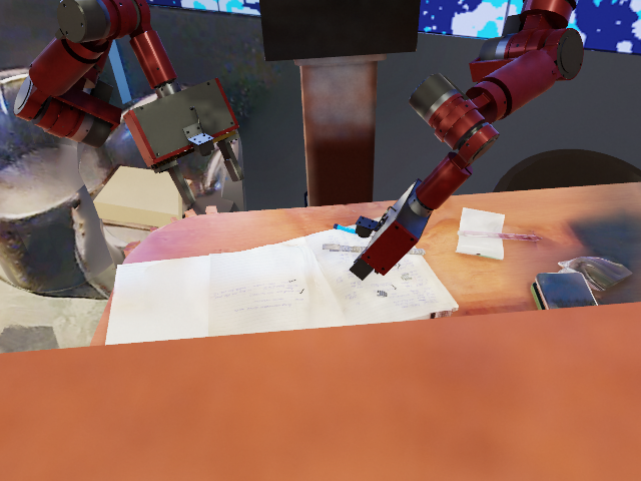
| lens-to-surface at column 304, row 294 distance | 94 cm |
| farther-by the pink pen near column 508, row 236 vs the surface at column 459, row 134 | 28 cm |
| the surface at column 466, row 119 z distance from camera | 75 cm |
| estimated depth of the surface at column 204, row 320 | 92 cm |
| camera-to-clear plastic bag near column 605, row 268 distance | 96 cm |
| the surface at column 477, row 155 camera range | 77 cm |
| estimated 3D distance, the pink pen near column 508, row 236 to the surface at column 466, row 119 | 36 cm |
